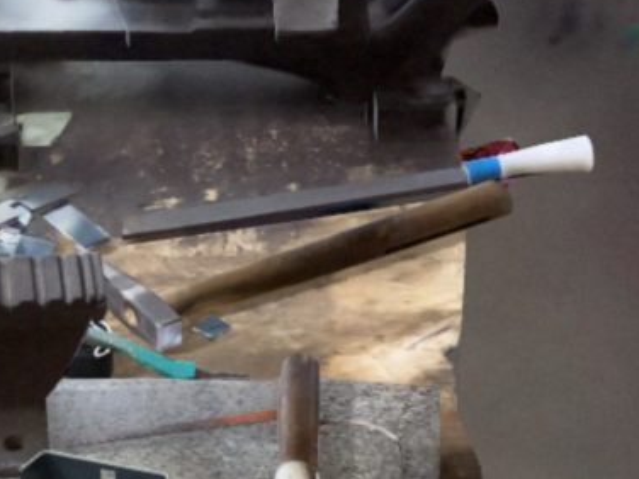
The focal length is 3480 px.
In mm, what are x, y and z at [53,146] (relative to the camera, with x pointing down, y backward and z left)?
(-72, -2701, 206)

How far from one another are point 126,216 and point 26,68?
0.649ft

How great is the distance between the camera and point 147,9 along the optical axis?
2.71 metres

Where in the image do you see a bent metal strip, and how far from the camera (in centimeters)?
[41, 473], 224.4 centimeters

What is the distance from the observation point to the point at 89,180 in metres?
2.65

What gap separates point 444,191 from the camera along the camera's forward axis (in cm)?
264.7

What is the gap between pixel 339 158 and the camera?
105.96 inches

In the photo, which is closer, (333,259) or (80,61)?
(333,259)

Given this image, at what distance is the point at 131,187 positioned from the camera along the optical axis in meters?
2.65

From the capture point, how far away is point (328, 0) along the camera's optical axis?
8.742 ft

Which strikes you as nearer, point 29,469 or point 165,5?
point 29,469

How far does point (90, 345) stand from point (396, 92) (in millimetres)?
407

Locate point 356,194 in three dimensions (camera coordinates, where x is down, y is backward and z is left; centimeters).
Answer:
(-3.4, -263.5, -2.8)

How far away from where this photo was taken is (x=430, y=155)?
2699 millimetres

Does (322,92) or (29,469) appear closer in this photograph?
(29,469)

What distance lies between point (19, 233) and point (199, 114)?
9.12 inches

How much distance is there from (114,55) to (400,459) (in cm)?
55.8

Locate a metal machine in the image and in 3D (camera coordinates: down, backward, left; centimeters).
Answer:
(250, 33), at (-16.0, -269.5, 5.3)

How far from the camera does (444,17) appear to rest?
106.30 inches
